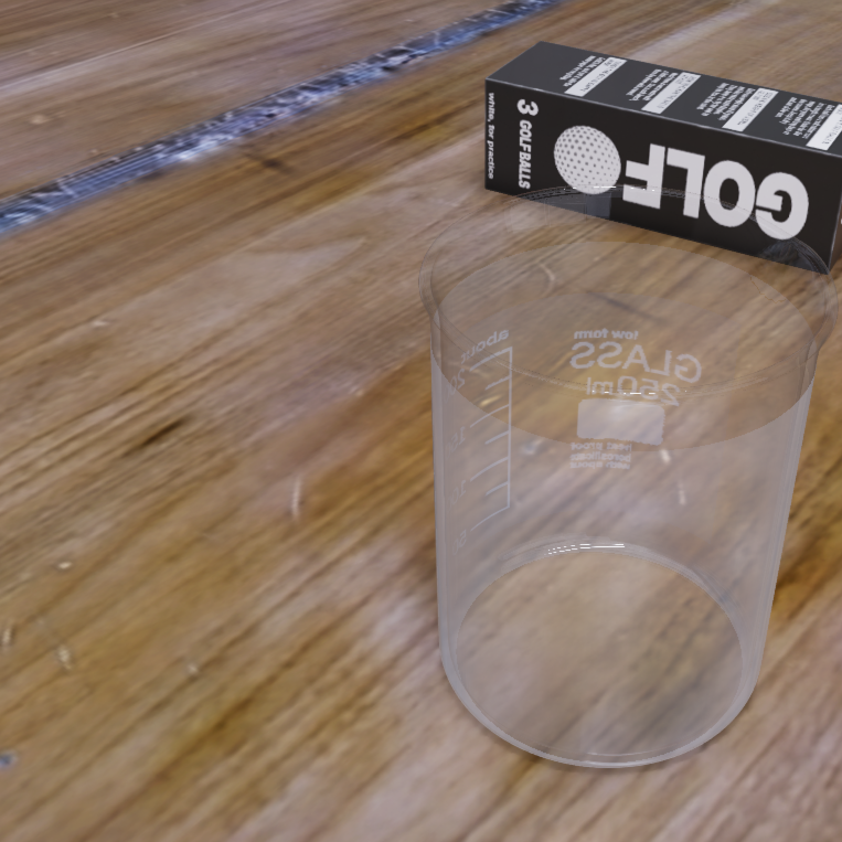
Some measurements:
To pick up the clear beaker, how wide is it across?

6.6 cm

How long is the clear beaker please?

11.5 cm

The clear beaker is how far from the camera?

20.4 cm

